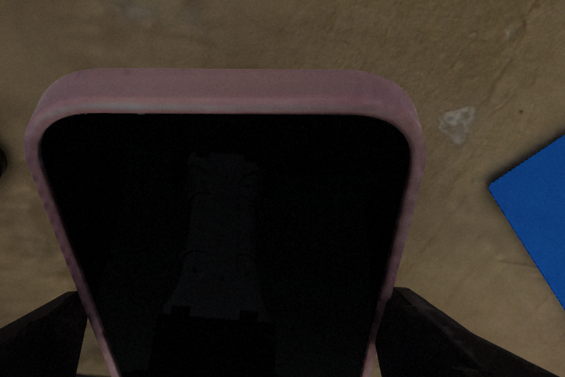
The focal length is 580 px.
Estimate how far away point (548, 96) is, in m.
0.252
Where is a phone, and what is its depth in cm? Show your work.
Position in the image: (272, 297)
Edge pixels: (66, 262), (399, 262)
Apparent size = 399 − 66 = 333 px
True size ≈ 7.4 cm
Depth = focal length × true size / apparent size = 580 × 7.4 / 333 = 12.9 cm
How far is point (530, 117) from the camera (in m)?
0.256
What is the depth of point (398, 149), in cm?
10.6
